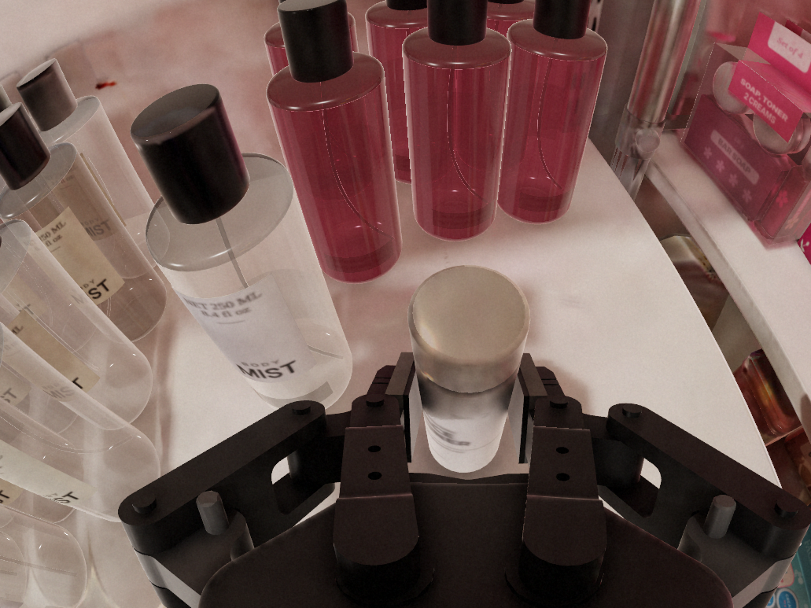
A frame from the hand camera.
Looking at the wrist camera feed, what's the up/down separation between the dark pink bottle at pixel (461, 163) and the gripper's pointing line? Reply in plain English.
Around 0.078 m up, I think.

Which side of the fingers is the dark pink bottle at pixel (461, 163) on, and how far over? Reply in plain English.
Probably 0.002 m to the left.

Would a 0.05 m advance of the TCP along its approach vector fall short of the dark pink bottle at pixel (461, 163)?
yes

